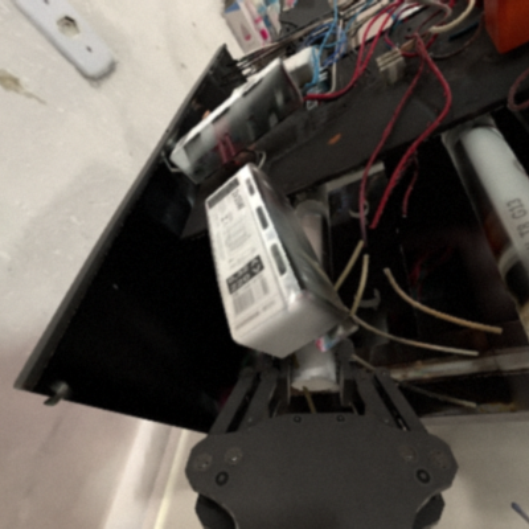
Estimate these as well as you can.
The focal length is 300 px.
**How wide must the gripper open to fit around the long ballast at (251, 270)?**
5 centimeters.

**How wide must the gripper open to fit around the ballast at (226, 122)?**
4 centimeters.

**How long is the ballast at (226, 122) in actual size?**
11 centimeters.

